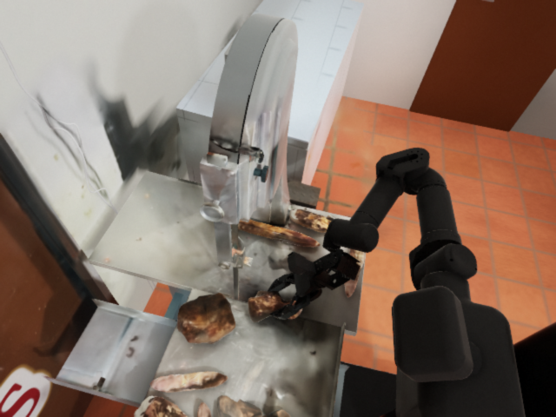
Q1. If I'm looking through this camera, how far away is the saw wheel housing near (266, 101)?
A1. roughly 61.1 cm

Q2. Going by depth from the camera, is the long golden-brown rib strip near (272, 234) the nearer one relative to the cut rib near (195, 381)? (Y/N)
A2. N

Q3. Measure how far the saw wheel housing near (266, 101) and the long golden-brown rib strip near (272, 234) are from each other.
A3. roughly 67.0 cm

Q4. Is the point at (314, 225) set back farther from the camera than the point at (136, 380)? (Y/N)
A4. Y

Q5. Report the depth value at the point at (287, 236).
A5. roughly 122.4 cm

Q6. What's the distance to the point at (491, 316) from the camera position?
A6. roughly 71.0 cm

